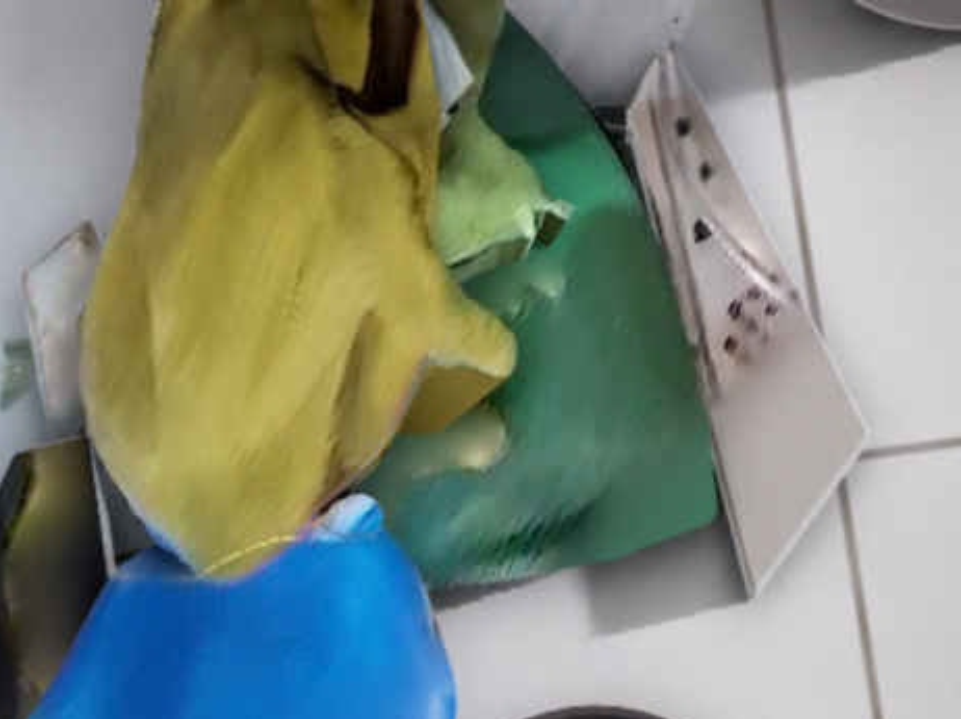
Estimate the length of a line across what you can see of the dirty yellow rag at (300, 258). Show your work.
Actual span ~ 11.5 cm
Opposite edges: (79, 313), (430, 226)
Apparent span = sqrt((430 - 79)**2 + (313 - 226)**2) = 362 px
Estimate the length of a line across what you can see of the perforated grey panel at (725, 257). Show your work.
Actual span ~ 16.6 cm
Opposite edges: (659, 50), (811, 521)
Apparent span = sqrt((811 - 659)**2 + (521 - 50)**2) = 495 px
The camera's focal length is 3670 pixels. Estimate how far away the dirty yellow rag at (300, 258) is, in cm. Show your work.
Depth = focal length * actual span / apparent span = 3670 * 11.5 / 362 = 116.6 cm
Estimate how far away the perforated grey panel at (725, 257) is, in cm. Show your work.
Depth = focal length * actual span / apparent span = 3670 * 16.6 / 495 = 123.1 cm
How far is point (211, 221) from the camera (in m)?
1.144
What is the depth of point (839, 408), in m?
1.196
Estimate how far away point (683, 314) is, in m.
1.204
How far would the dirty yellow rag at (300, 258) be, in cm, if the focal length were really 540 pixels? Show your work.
Depth = focal length * actual span / apparent span = 540 * 11.5 / 362 = 17.2 cm
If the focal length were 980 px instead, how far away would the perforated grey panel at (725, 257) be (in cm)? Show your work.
Depth = focal length * actual span / apparent span = 980 * 16.6 / 495 = 32.9 cm
